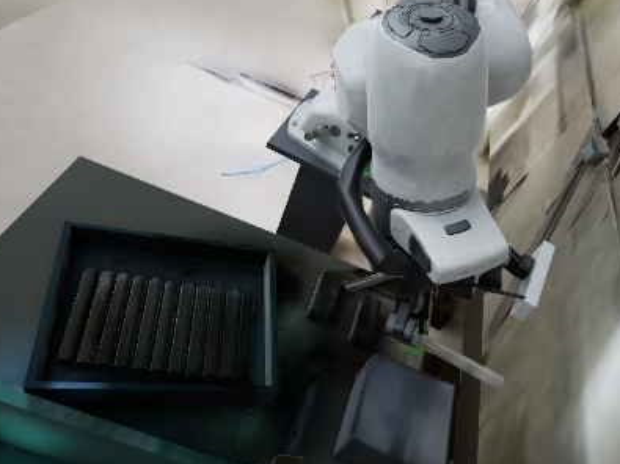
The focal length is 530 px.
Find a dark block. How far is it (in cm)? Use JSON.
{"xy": [330, 286], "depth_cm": 77.1}
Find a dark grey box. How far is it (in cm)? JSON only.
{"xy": [394, 422], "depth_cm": 61.4}
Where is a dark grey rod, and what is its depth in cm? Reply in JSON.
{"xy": [121, 282], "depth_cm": 67.4}
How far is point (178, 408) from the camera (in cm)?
61.5
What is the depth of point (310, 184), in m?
0.988
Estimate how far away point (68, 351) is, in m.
0.598
